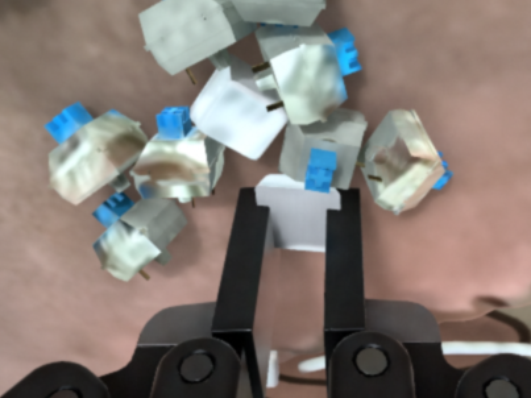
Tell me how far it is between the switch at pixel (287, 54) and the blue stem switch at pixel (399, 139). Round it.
3 centimetres

